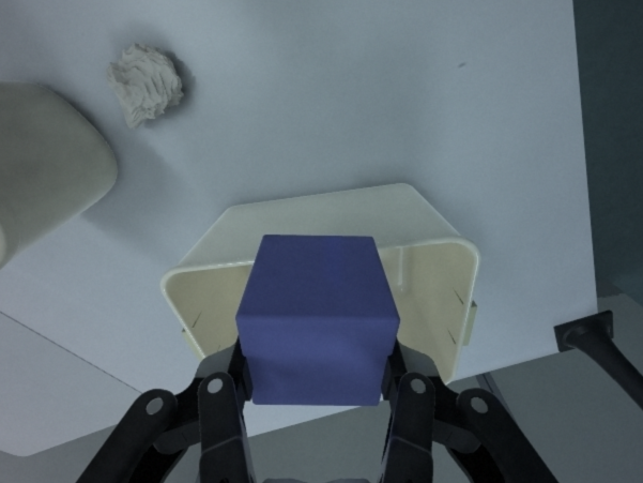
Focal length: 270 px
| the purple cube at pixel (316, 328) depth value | 3.8 in. |
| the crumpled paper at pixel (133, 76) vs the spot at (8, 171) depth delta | 1.5 in. |
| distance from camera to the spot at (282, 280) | 4.4 in. |
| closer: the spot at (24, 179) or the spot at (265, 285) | The spot at (265, 285). |
